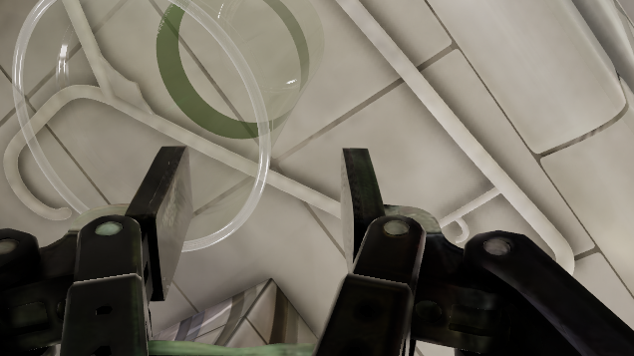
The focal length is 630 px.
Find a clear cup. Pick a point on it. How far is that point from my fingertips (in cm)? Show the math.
Where the fingertips would meet: pixel (267, 177), depth ≈ 17.0 cm
Clear cup: pixel (152, 83), depth ≈ 26.5 cm
Ahead = object depth − fingertip depth = 26.5 − 17.0 = 9.5 cm
Right of the fingertips ≈ -5.5 cm
Down from the fingertips ≈ -3.1 cm
Distance = √(ahead² + right² + down²) = √(9.5² + (-5.5)² + (-3.1)²) = 11.4 cm
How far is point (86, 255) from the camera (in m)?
0.114
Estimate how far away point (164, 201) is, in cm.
14.0
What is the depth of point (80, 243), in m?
0.118
